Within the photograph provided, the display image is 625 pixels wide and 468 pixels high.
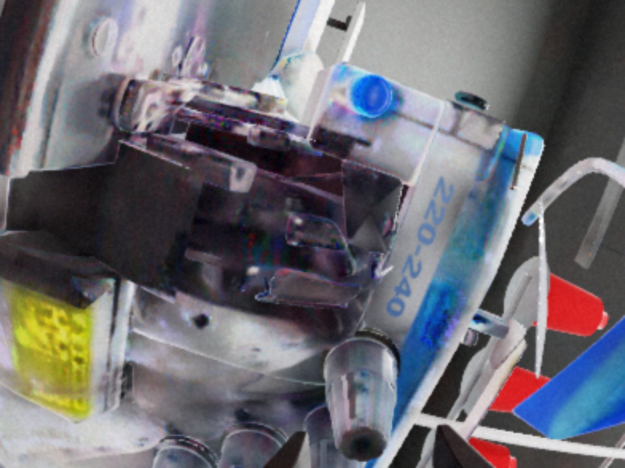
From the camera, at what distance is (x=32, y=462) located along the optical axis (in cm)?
18.6

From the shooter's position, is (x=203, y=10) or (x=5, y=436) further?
(x=5, y=436)

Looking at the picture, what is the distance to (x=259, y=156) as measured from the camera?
0.145 m

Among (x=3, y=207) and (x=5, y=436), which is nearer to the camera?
(x=3, y=207)

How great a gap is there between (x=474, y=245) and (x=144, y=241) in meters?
0.108

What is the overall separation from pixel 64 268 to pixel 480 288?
14.0cm

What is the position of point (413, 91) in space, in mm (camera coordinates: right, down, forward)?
(31, -44, 127)

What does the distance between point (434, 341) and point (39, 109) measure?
0.478 feet

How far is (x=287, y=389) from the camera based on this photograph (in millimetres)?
152

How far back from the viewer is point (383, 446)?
0.109 metres

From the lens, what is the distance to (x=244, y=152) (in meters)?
0.145

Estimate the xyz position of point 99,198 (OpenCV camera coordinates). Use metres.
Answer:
(-0.068, -0.011, 0.127)

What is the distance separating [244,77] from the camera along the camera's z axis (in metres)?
0.221

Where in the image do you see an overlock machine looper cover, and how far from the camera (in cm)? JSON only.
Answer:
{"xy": [19, 266], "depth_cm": 11.9}

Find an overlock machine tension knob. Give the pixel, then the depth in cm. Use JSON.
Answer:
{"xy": [356, 432], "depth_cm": 10.8}

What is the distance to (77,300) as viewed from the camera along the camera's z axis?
0.395 ft

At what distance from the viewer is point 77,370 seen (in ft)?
0.433

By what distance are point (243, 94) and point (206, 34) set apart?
38 millimetres
